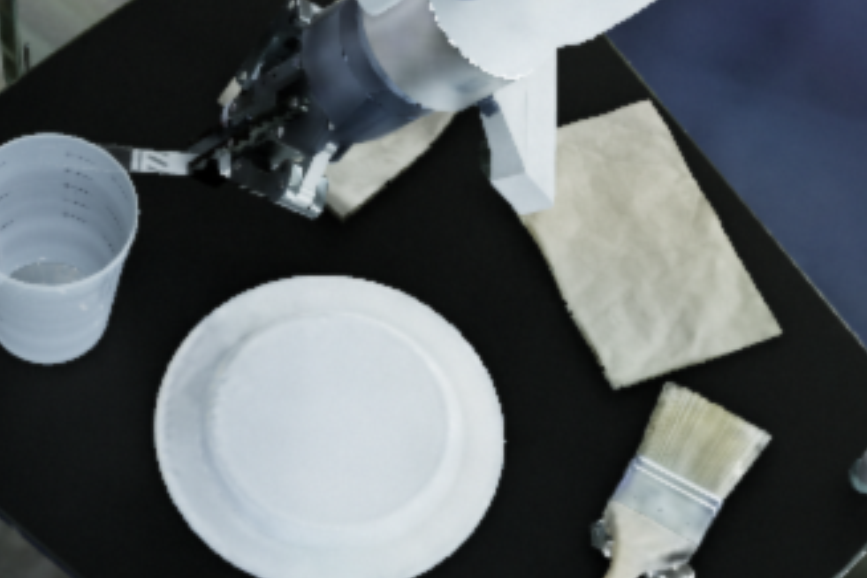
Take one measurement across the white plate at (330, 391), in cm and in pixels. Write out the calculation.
Physical span ≈ 19.1 cm
Opposite edges: (153, 434), (503, 434)
Span in pixels = 503 - 153 = 350 px
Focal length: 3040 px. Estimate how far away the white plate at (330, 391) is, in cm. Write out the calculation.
Distance from the camera = focal length · physical span / span in pixels = 3040 · 19.1 / 350 = 165.9 cm
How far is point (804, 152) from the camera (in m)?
2.020
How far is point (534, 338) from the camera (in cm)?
170.3
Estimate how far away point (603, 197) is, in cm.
174.5
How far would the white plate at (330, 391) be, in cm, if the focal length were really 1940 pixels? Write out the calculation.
Distance from the camera = focal length · physical span / span in pixels = 1940 · 19.1 / 350 = 105.9 cm
